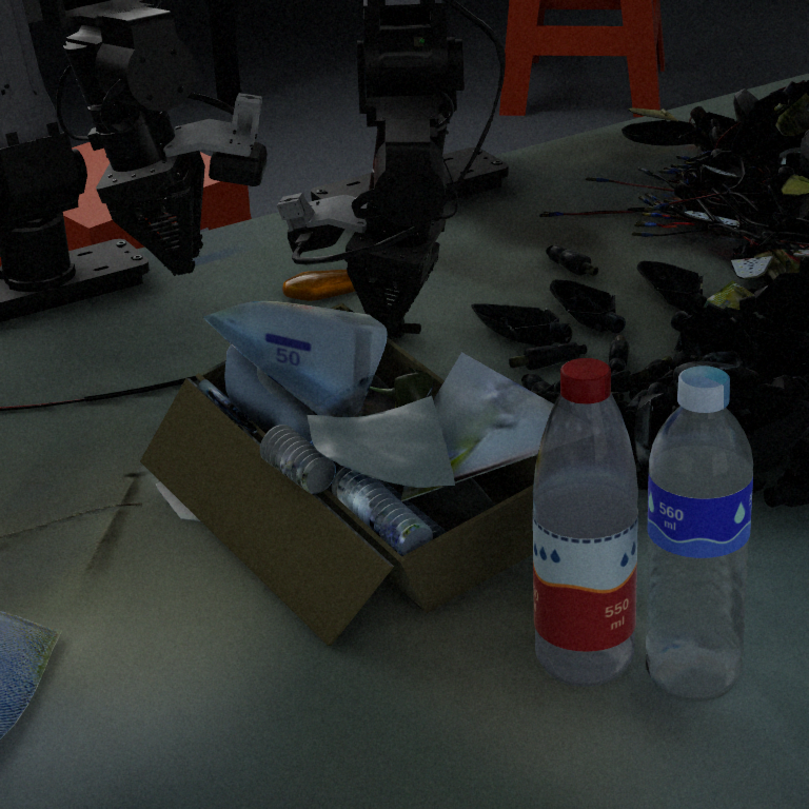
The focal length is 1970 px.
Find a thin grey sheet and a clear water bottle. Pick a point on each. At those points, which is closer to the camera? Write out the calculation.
Thin grey sheet: at (412, 445), depth ≈ 135.2 cm
Clear water bottle: at (695, 476), depth ≈ 118.3 cm
Compare the depths: 118.3 < 135.2
Answer: clear water bottle
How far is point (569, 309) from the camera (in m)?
1.765
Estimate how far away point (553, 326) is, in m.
1.700
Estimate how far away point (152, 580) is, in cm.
142.1
